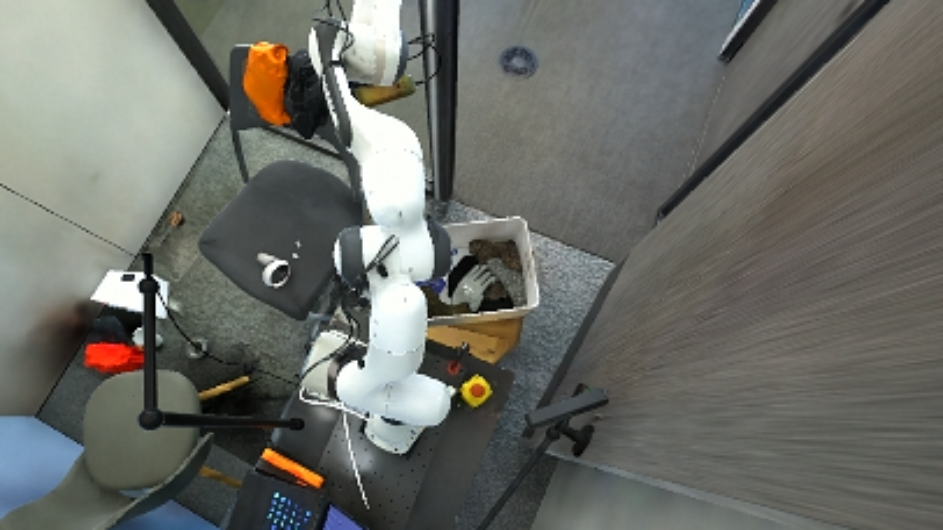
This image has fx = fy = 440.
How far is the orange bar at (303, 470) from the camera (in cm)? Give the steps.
Actual size ~ 19.4 cm
Edges: (265, 450), (325, 482)
Size in pixels = sqrt((325 - 265)**2 + (482 - 450)**2) = 68 px
Depth = focal length * actual size / size in pixels = 440 * 19.4 / 68 = 125.5 cm
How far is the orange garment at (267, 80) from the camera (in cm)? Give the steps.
Actual size ~ 20.6 cm
Edges: (267, 44), (267, 120)
Size in pixels = 120 - 44 = 76 px
Depth = focal length * actual size / size in pixels = 440 * 20.6 / 76 = 119.3 cm
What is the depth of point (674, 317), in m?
0.948
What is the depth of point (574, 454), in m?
1.069
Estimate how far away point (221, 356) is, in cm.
220.9
